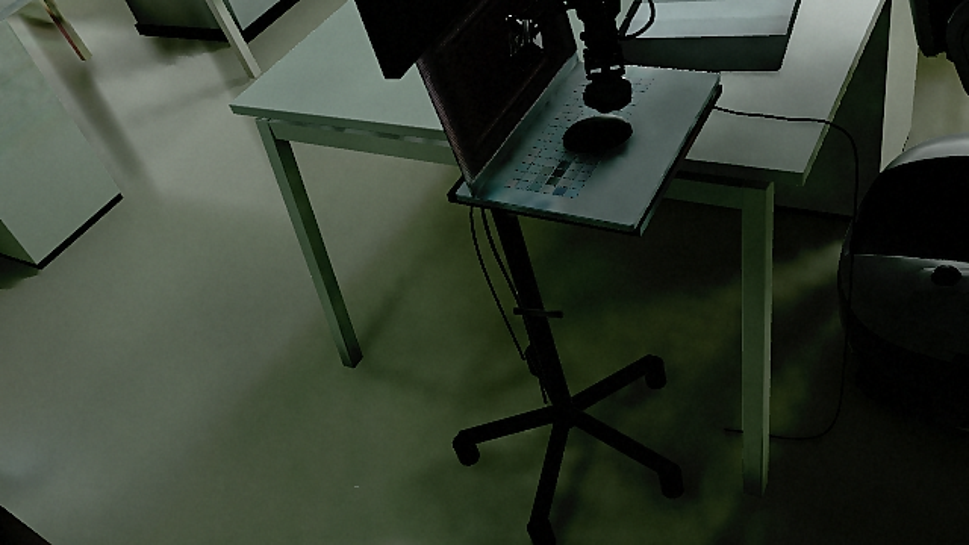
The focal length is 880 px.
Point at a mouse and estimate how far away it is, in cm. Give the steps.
Pixel: (606, 127)
Edge pixels: (563, 142), (631, 125)
Apparent size = √((631 − 563)² + (142 − 125)²) = 70 px
True size ≈ 9.6 cm
Distance = focal length × true size ÷ apparent size = 880 × 9.6 ÷ 70 = 120.7 cm
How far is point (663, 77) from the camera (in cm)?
131.8
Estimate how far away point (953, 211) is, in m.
1.821
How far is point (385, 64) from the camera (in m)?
0.880
